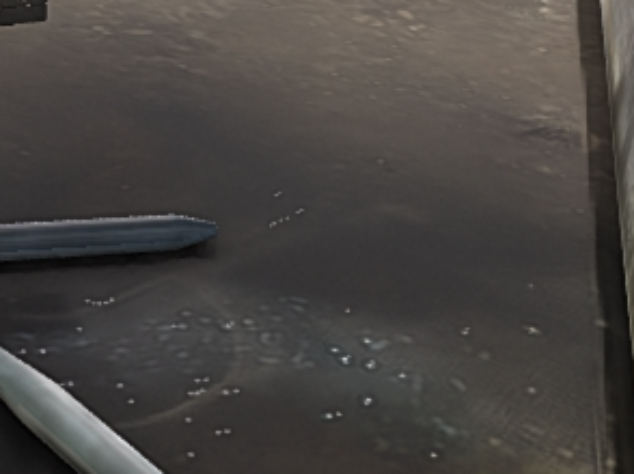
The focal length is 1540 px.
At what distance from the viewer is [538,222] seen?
0.732m

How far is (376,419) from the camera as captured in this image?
563 millimetres

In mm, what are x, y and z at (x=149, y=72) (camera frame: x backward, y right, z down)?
(-823, -89, -88)

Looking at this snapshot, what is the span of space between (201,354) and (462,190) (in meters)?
0.213

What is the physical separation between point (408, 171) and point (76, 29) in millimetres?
222

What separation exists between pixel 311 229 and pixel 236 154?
0.257ft

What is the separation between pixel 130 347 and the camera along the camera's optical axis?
57.9 cm

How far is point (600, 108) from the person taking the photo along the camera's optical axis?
875 millimetres

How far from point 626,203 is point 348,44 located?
37.4 centimetres

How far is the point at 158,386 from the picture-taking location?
1.835ft

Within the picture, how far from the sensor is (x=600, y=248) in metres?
0.718

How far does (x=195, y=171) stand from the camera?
725 mm

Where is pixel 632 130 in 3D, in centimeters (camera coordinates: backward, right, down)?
(-57.5, 11.5, -3.8)

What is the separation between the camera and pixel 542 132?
0.831 metres

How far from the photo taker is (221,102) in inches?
31.57

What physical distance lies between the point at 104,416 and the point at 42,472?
41 millimetres

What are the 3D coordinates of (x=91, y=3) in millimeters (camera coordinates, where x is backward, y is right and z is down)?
(-903, -132, -136)

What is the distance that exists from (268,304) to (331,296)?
2.9cm
